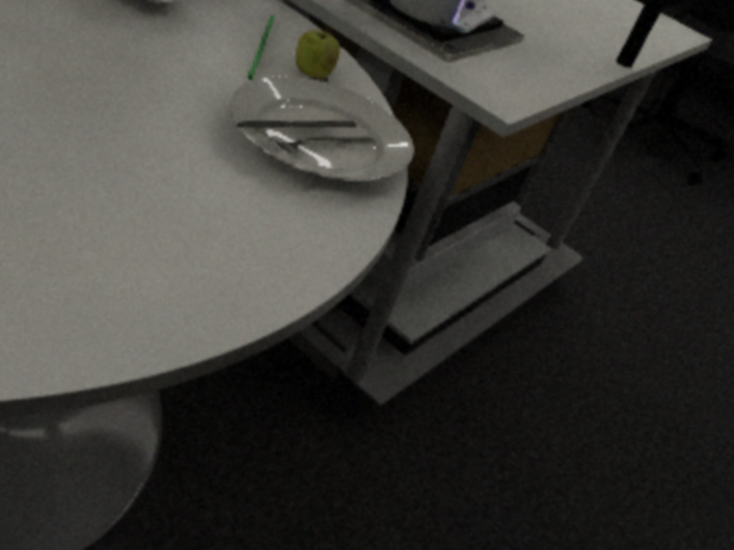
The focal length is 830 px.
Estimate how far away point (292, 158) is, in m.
1.04
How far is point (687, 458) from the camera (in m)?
1.96
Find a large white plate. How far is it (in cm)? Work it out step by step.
Position in the image: (393, 149)
Opposite edges: (231, 98), (412, 158)
Span in pixels = √((412 − 231)² + (158 − 98)²) = 191 px
True span ≈ 25.4 cm
Distance from the camera = focal length × true span / span in pixels = 830 × 25.4 / 191 = 110.4 cm
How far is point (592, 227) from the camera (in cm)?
270.2
